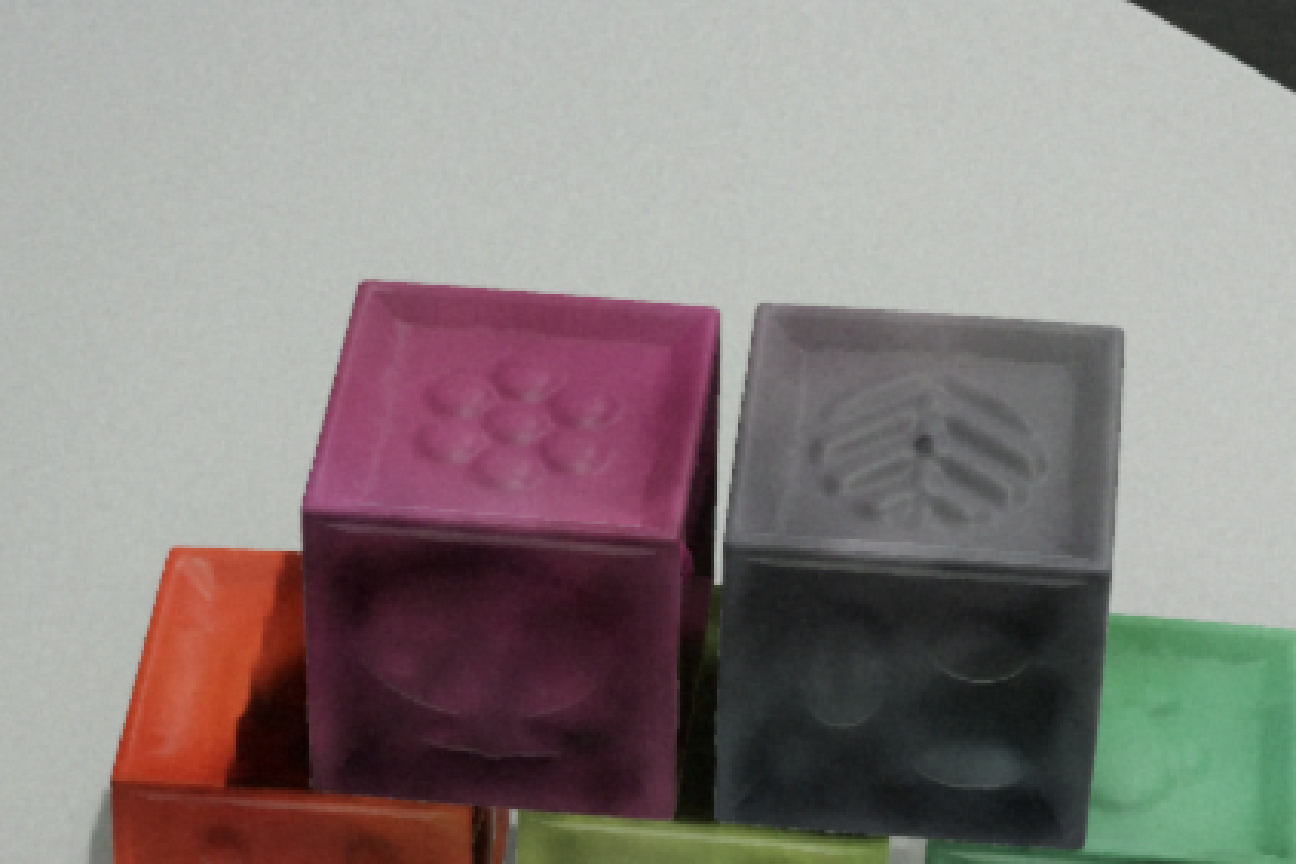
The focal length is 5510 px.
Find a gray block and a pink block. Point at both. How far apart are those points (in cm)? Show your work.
Gray block: at (893, 586), depth: about 76.5 cm
Pink block: at (473, 592), depth: about 76.9 cm
Gap in the image plane: about 5.9 cm
Depth gap = 76.9 - 76.5 = 0.4 cm
Straight-line distance = sqrt(gap in the image plane^2 + depth gap^2) = sqrt(5.9^2 + 0.4^2) = 5.9 cm
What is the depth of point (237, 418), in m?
0.946
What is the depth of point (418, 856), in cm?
80.4
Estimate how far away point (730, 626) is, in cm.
76.7
